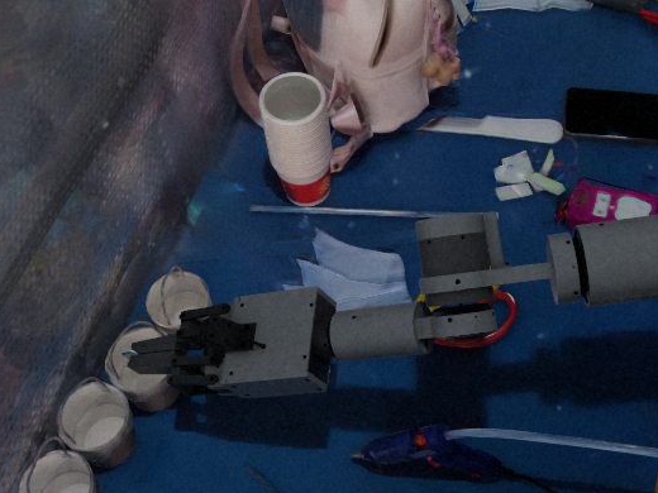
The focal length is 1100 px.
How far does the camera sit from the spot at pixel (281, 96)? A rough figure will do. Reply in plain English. Depth: 123 centimeters.
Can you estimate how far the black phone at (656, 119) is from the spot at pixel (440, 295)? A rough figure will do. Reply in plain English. It comes to 52 centimeters.
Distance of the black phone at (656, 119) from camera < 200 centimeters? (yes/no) Yes
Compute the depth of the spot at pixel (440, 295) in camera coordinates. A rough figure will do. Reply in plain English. 94 centimeters.
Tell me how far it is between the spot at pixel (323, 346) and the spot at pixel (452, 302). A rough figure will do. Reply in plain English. I'd say 14 centimeters.
